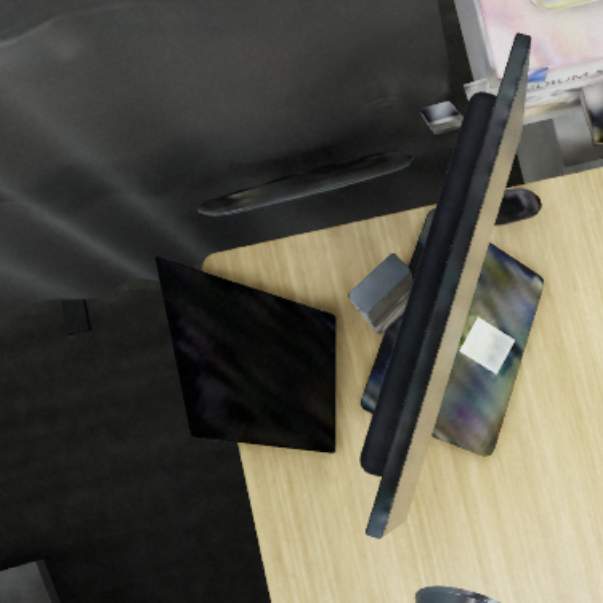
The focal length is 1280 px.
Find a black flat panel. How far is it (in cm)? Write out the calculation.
Position in the image: (236, 334)
Edges: (173, 347), (336, 365)
Apparent size = √((336 − 173)² + (365 − 347)²) = 164 px
Actual size ≈ 20.4 cm
Distance = focal length × actual size / apparent size = 1280 × 20.4 / 164 = 159.2 cm
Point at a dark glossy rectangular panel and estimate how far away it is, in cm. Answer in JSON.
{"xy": [489, 310], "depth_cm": 161.9}
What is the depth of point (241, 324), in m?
1.594
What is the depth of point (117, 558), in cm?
229.1
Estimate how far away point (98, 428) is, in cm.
232.4
